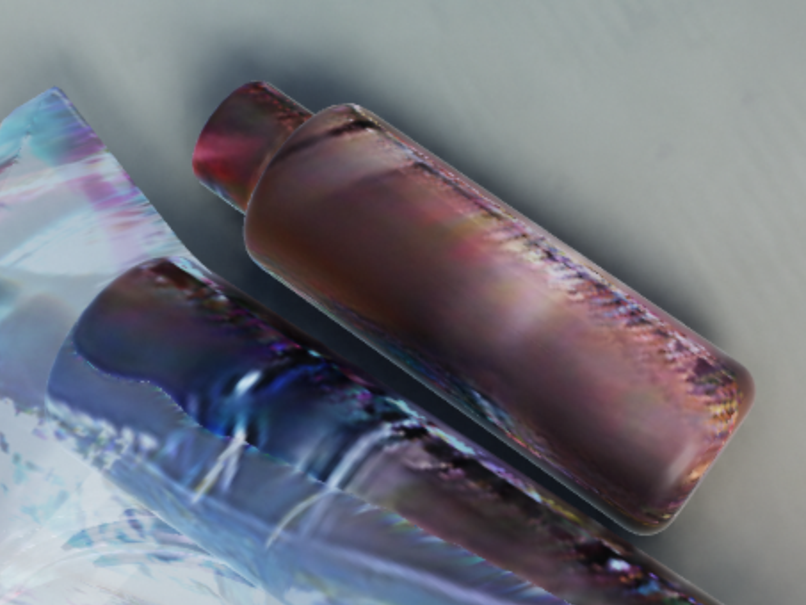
width of the reddish-brown drinking flask at (470,322) - 5.7 cm
the reddish-brown drinking flask at (470,322) end-to-end length - 18.1 cm
